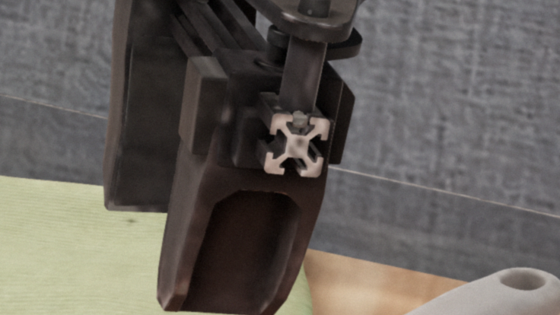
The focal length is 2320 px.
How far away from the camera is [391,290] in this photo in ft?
1.972

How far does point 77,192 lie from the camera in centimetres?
59.0

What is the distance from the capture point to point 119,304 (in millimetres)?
524

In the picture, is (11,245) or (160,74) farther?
(11,245)

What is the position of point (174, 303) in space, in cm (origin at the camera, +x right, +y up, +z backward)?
(-1.9, -2.6, -41.3)

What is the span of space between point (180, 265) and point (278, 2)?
52 millimetres

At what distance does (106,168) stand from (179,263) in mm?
63

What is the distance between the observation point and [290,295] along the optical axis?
1.813 feet

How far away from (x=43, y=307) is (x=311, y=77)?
0.508 ft

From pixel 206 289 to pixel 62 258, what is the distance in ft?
0.443

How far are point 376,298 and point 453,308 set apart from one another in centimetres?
8.0

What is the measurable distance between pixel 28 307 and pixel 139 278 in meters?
0.032

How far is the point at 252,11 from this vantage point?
1.493 feet

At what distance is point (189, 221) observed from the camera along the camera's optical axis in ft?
1.320

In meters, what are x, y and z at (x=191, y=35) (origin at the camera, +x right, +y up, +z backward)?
(-0.017, 0.023, -0.441)

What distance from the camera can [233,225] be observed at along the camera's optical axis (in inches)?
16.30

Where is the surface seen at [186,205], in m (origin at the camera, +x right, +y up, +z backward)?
(-0.016, -0.008, -0.405)

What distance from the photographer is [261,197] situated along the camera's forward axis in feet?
1.351

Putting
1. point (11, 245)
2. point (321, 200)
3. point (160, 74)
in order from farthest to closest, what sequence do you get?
point (11, 245), point (160, 74), point (321, 200)

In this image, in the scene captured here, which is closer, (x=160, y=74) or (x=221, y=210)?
(x=221, y=210)

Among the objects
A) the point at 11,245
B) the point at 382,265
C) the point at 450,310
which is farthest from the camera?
the point at 382,265

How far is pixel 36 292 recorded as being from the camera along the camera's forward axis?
1.729ft

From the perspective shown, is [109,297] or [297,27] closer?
[297,27]
